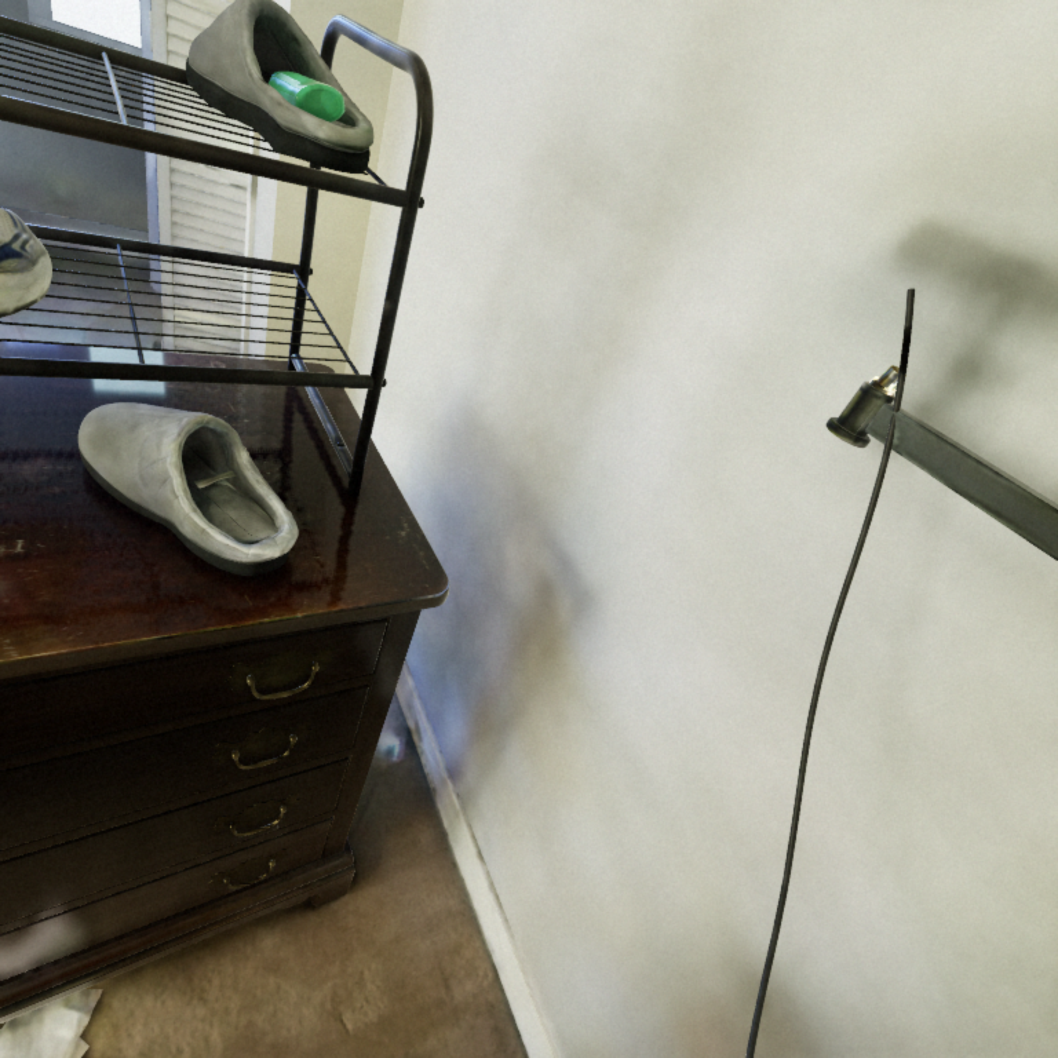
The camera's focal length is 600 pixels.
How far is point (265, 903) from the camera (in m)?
0.93
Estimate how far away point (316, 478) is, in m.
0.69
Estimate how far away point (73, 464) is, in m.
0.58
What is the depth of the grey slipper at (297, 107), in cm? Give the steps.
Physical size ≈ 18.7 cm
Opposite edges: (212, 22), (363, 173)
Apparent size = √((363 - 212)² + (173 - 22)²) = 214 px
Depth = focal length · physical size / apparent size = 600 · 18.7 / 214 = 52.4 cm
